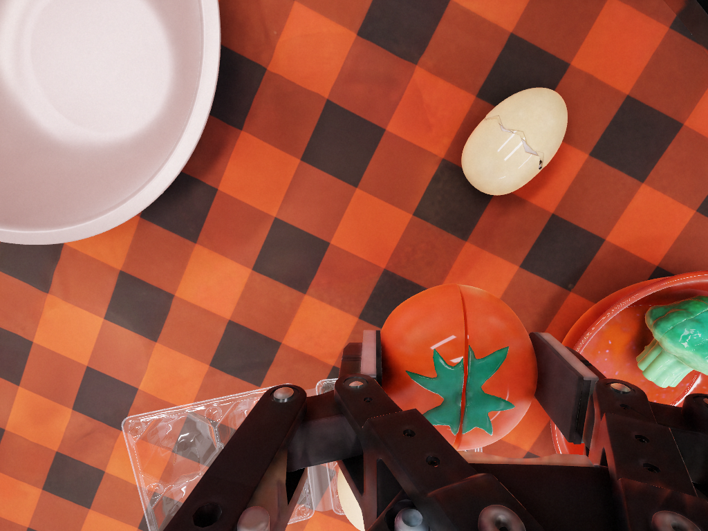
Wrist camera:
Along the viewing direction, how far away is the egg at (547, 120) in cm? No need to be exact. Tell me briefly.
Estimated at 22cm.
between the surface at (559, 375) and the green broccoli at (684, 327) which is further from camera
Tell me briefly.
The green broccoli at (684, 327) is the farther one.
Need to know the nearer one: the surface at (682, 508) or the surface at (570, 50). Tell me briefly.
The closer one is the surface at (682, 508).
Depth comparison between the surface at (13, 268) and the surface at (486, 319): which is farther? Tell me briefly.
Farther: the surface at (13, 268)
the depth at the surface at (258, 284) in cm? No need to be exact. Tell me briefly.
Its depth is about 29cm.
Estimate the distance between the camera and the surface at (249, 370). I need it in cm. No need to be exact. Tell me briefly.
I'd estimate 30cm.
